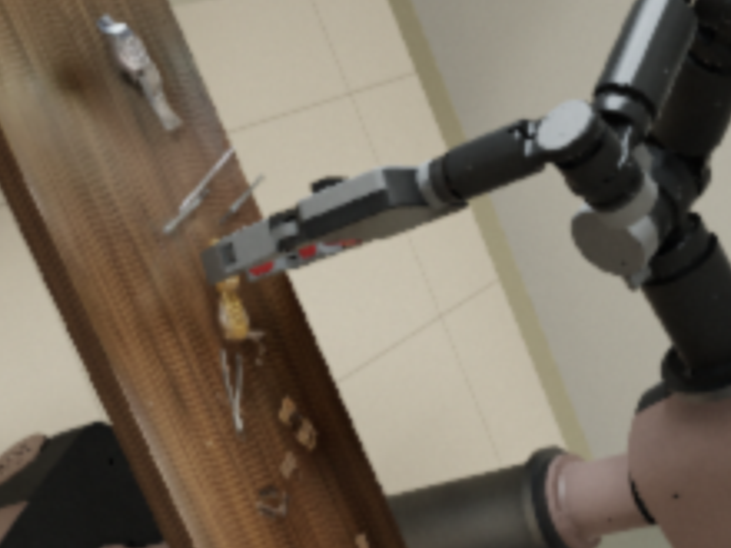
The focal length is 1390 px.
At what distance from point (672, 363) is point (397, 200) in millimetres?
516

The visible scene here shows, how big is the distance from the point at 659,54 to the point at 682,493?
23.51 inches

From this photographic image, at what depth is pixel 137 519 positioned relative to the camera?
247.8 centimetres

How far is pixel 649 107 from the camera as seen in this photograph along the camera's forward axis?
1.304 metres

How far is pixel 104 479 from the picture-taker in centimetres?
244.4

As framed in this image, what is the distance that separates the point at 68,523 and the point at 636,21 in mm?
1439

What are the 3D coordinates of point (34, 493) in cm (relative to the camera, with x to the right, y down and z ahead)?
(-55.4, 36.7, 231.6)

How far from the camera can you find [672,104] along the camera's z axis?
1.462m

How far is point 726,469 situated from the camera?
5.302ft

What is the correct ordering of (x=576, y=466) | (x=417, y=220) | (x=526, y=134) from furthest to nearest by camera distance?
(x=576, y=466), (x=417, y=220), (x=526, y=134)

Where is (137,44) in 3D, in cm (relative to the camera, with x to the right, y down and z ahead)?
(-23.9, -23.9, 148.2)

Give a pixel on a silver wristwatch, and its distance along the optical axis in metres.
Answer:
[124,44], 1.466 metres

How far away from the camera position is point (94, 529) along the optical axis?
2.393 metres

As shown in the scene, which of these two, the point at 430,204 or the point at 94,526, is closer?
the point at 430,204

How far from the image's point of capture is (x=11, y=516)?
7.481 feet

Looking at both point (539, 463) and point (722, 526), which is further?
point (539, 463)

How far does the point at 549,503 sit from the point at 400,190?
2.196ft

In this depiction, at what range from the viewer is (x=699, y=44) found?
1.391m
